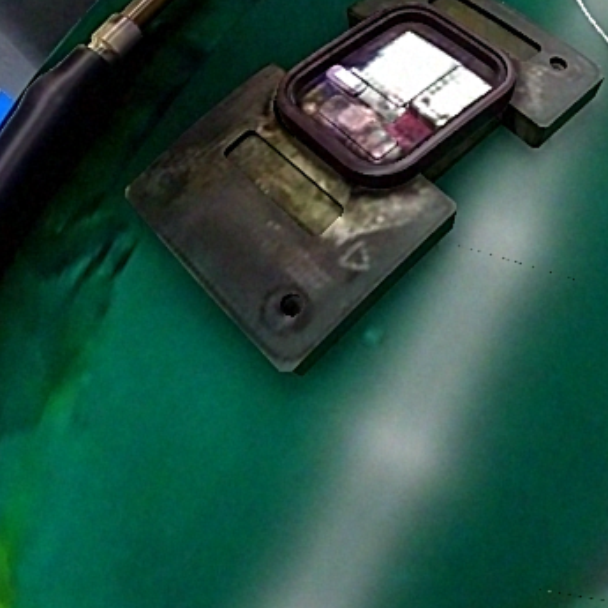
1. Based on this photo, what's the distance between the spot at pixel x=226, y=101 and the spot at pixel x=533, y=404, in m? Number only.
0.088
2. From the camera, how far is the dark case at pixel x=429, y=83, in m? Number only.
0.089
3. How far would I have to move to get from the black soldering iron at pixel x=6, y=173 to the dark grey jig at pixel x=254, y=187 in a straight line, in m? Number only.
0.065
4. How far back from the lens is the spot at pixel x=346, y=145, in m? Number only.
0.090
5. what's the real distance the spot at pixel x=7, y=62 to the dark case at pixel x=429, y=83
Measure in m. Number only.
0.193
6. Out of the spot at pixel x=533, y=404 and the spot at pixel x=7, y=62, which is closer in?
spot at pixel x=533, y=404
7. Between the spot at pixel x=14, y=150 and the spot at pixel x=481, y=305, what's the distance, in m? Number only.
0.111
8. Work out how far the spot at pixel x=459, y=520 is from the spot at pixel x=346, y=145. Measure in m. Number only.
0.072
